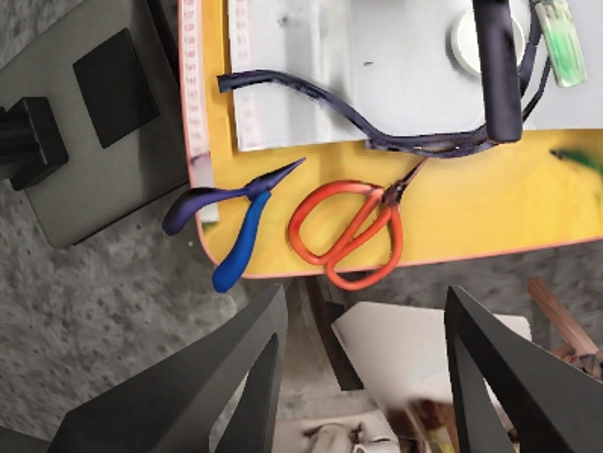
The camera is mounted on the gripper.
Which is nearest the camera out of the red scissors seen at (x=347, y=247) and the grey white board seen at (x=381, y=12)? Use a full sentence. Comparing how far the red scissors seen at (x=347, y=247) and the grey white board seen at (x=381, y=12) are from the camera, the nearer is the grey white board.
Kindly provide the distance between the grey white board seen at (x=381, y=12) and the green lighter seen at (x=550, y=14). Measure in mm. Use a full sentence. The actual distance between the grey white board seen at (x=381, y=12) and the green lighter seen at (x=550, y=14) is close to 125 millimeters.
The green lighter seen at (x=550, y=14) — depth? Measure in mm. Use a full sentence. The distance from the camera to the green lighter seen at (x=550, y=14) is 202 millimeters.
